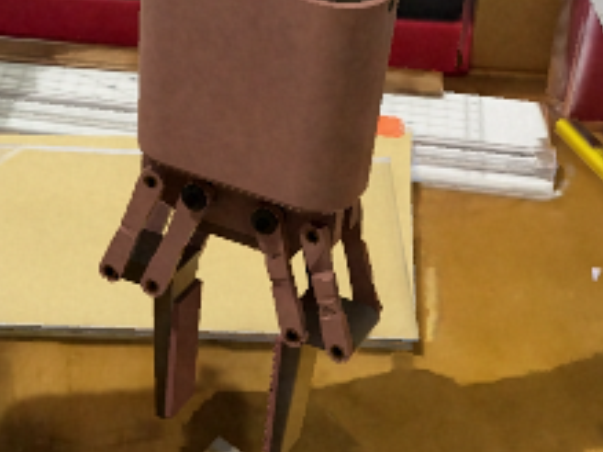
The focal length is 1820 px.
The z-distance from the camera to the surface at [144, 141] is 654 mm.
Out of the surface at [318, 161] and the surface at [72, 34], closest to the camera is the surface at [318, 161].
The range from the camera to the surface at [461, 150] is 958 mm.
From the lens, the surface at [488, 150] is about 956 mm away.
